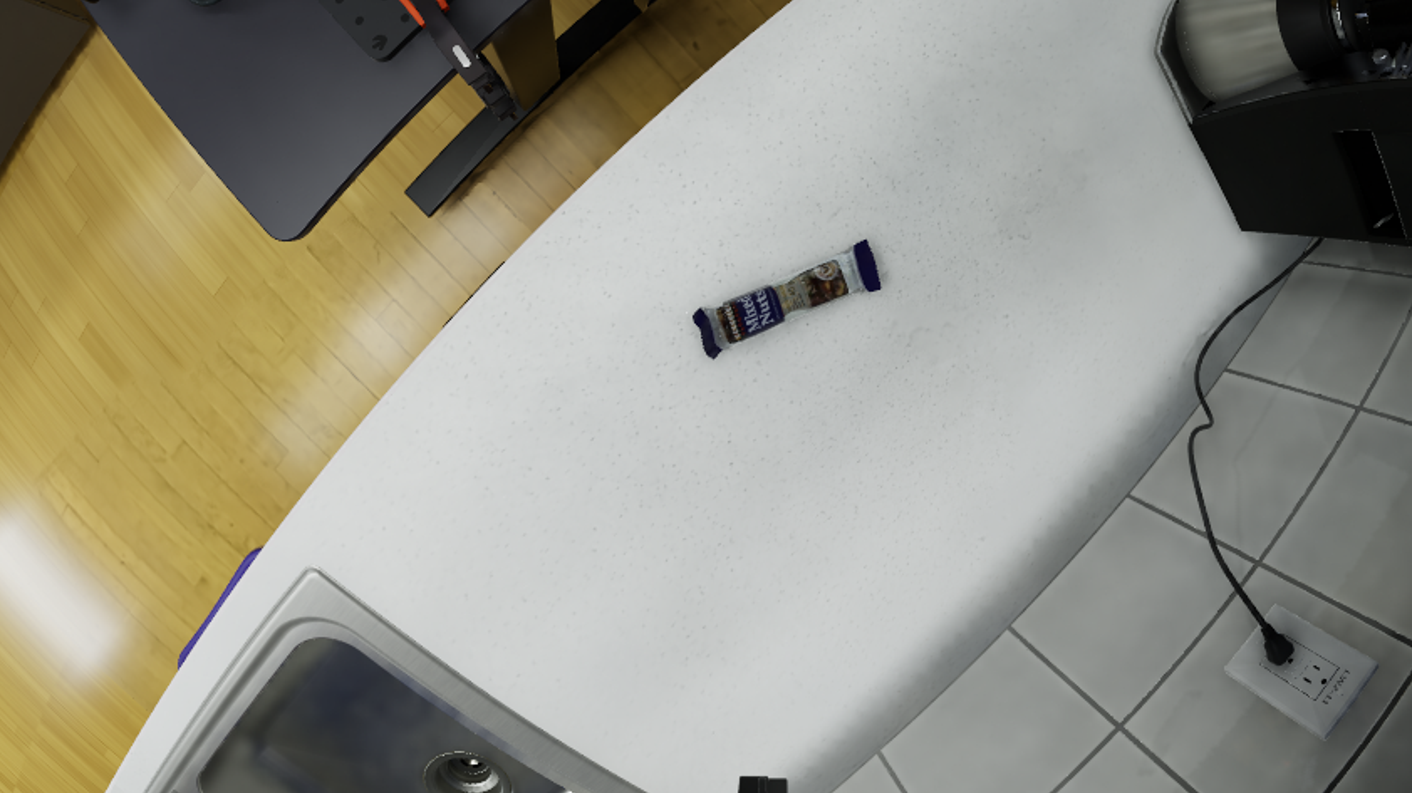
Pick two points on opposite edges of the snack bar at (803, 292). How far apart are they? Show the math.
Real span ≈ 15.9 cm
Edge pixels: (701, 336), (875, 262)
Span in the image = √((875 − 701)² + (336 − 262)²) = 189 px
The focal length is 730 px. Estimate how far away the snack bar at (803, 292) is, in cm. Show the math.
Distance from the camera = focal length × real span / span in the image = 730 × 15.9 / 189 = 61.4 cm
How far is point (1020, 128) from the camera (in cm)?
63.5
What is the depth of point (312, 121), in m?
0.44
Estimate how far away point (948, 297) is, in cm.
64.6
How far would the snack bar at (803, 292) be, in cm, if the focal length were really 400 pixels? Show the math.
Distance from the camera = focal length × real span / span in the image = 400 × 15.9 / 189 = 33.7 cm
